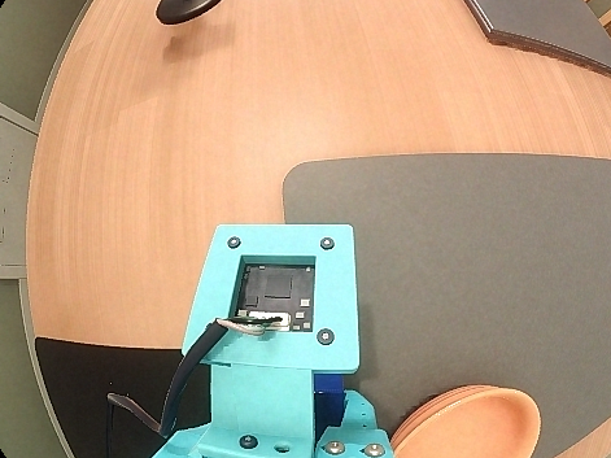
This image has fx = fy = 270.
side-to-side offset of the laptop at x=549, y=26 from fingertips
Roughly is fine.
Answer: 10 inches right, roughly.
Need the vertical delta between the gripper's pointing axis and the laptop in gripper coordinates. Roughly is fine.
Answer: Moving 12 inches up aligns it.
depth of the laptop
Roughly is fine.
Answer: Its depth is about 7 inches.
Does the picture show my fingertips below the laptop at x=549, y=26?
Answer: Yes.
